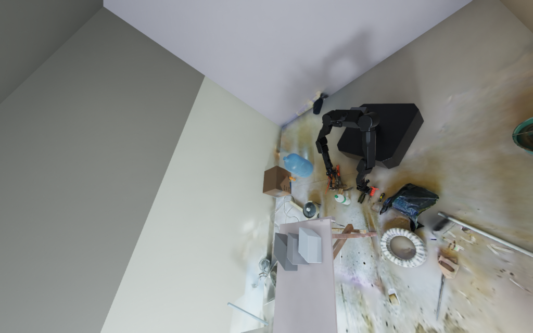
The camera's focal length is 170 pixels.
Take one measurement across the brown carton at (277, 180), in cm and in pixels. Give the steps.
Actual size ~ 54.0 cm
Opposite edges: (277, 165), (277, 197)
Apparent size = 197 - 165 = 32 px
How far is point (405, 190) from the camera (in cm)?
145.5
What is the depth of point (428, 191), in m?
1.369
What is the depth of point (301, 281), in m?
1.165
